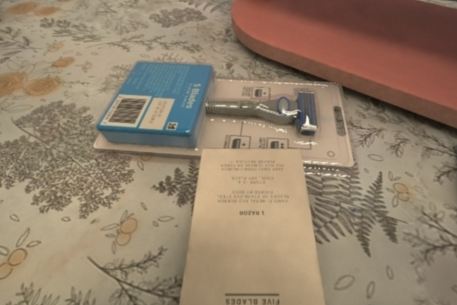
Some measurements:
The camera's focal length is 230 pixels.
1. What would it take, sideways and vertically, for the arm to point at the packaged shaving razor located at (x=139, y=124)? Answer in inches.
Left by 2.8 in, up by 2.2 in
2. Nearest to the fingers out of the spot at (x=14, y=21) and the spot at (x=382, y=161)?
The spot at (x=382, y=161)
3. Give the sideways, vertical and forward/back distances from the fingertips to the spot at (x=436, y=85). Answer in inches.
Right by 5.9 in, up by 3.2 in, forward by 4.6 in
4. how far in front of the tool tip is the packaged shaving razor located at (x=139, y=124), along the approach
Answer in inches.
3.3 in
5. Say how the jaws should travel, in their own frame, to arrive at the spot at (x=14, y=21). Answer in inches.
Left by 11.7 in, up by 6.4 in, forward by 10.1 in
